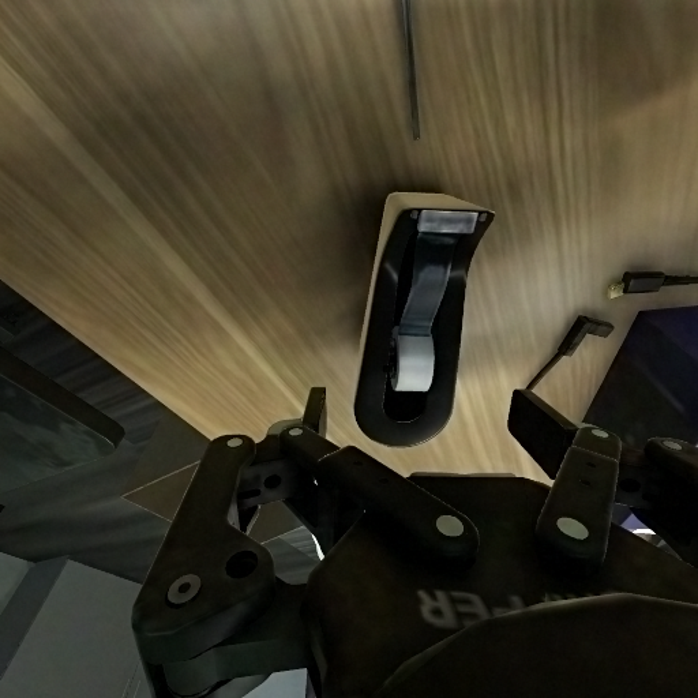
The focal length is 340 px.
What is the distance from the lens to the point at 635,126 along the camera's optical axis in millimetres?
171

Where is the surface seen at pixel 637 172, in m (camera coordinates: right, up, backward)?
(0.157, 0.096, -0.185)

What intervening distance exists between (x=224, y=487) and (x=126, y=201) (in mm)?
190

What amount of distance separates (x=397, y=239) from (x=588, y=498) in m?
0.117

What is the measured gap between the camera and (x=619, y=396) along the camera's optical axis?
27.0cm

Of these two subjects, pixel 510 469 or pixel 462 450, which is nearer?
pixel 462 450

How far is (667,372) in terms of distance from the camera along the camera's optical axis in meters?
0.223

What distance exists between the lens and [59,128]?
0.173 m

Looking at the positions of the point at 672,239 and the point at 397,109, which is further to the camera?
the point at 672,239

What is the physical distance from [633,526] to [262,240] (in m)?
0.370

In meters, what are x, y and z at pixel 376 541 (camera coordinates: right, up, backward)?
(0.006, -0.042, -0.073)

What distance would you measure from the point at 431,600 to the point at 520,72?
209 millimetres

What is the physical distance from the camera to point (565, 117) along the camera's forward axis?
0.169 m

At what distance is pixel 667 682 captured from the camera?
0.096 feet

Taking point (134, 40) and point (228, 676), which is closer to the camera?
point (228, 676)

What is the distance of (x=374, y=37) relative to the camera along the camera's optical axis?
15.0cm

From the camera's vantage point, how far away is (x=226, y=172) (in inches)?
7.31
